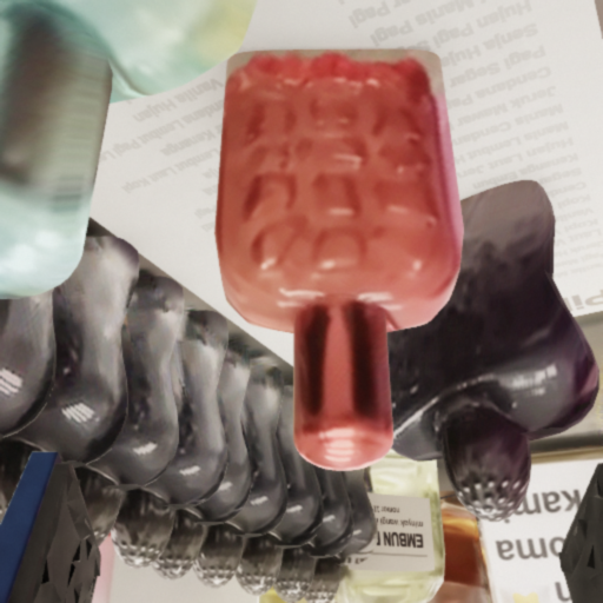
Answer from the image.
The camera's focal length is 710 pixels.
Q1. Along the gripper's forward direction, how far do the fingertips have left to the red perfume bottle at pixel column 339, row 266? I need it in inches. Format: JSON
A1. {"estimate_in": 2.6}

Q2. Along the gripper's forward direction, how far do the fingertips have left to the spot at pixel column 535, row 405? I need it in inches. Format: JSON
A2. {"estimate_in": 3.1}

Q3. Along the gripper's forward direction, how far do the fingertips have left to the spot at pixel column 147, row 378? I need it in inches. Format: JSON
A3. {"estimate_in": 5.2}

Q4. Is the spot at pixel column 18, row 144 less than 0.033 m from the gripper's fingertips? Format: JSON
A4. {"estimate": false}

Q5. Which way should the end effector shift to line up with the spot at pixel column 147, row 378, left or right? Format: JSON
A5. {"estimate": "left"}

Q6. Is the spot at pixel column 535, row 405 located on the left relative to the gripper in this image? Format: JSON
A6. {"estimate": false}

